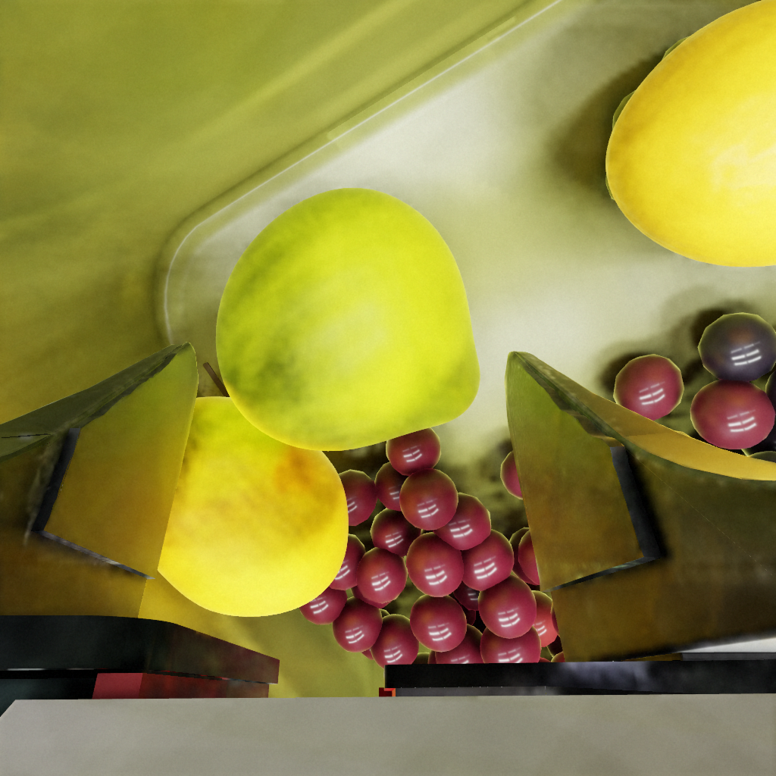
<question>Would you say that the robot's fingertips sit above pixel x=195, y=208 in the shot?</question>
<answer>no</answer>
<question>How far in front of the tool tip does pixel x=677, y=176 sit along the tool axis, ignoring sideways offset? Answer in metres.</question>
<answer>0.011</answer>
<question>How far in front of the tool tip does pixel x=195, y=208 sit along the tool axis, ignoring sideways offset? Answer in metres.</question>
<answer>0.066</answer>
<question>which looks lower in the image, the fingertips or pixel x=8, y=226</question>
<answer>the fingertips</answer>
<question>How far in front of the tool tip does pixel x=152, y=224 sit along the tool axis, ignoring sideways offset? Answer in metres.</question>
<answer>0.053</answer>
